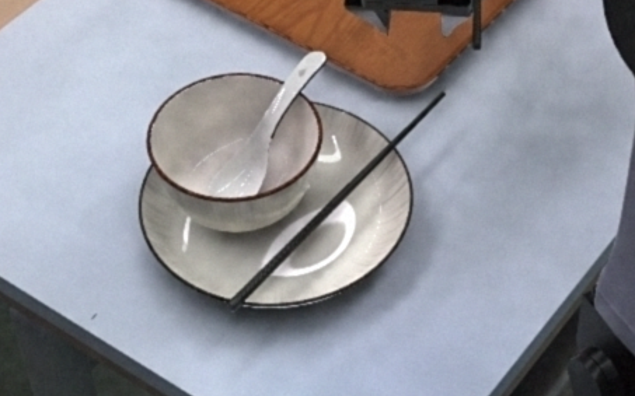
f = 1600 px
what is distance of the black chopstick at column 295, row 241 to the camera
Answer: 105.1 cm
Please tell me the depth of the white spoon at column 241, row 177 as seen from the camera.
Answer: 110.6 cm
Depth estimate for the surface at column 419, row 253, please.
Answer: 108.6 cm
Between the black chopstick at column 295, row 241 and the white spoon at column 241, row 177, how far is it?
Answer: 8.0 cm
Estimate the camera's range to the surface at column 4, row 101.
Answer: 119.7 cm
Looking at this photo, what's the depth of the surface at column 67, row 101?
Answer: 119.5 cm
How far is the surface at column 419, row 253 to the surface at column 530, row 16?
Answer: 25.6 cm
